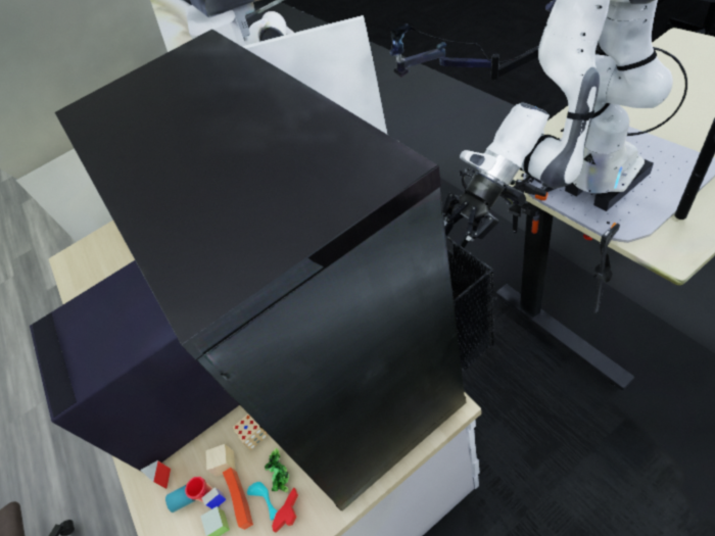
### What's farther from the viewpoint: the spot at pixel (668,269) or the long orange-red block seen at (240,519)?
The spot at pixel (668,269).

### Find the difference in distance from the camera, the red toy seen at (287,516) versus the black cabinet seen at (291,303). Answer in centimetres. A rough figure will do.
51 centimetres.

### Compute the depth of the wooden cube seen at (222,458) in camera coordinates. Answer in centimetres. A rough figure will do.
121 centimetres.

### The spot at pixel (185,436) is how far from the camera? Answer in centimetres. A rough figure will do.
129 centimetres.

